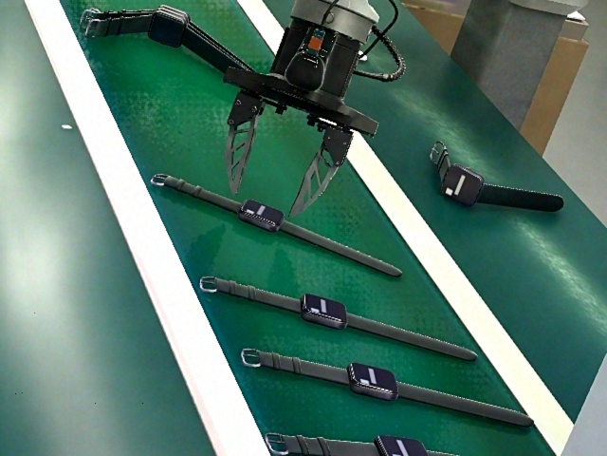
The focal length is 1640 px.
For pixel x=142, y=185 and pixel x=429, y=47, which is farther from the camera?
Pixel x=429, y=47

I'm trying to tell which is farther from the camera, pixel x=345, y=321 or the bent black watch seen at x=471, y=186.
The bent black watch seen at x=471, y=186

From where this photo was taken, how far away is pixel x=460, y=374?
1.40 m

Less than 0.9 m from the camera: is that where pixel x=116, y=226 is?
No

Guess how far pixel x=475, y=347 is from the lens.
1.45 m

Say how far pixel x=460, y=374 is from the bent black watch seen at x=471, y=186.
0.36 m

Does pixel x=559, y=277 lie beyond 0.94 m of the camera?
Yes

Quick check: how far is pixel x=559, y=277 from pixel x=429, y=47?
0.62 m

